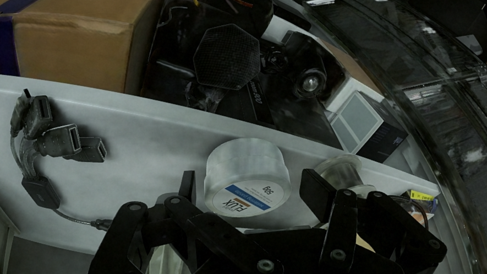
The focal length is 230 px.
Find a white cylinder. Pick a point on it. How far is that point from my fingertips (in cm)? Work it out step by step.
Where the fingertips would meet: at (248, 177), depth: about 16.4 cm
White cylinder: at (257, 163), depth: about 13.9 cm
Ahead = object depth - fingertip depth = 13.9 - 16.4 = -2.5 cm
Right of the fingertips: about 0.3 cm
Down from the fingertips: about -1.0 cm
Distance = sqrt(ahead^2 + right^2 + down^2) = sqrt((-2.5)^2 + 0.3^2 + (-1.0)^2) = 2.7 cm
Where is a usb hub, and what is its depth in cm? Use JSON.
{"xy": [53, 146], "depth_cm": 11.6}
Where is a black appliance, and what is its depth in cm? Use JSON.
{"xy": [291, 53], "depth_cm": 42.7}
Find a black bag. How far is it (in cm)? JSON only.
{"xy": [213, 37], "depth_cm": 30.3}
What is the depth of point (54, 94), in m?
0.112
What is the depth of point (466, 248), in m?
0.218
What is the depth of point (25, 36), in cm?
16.0
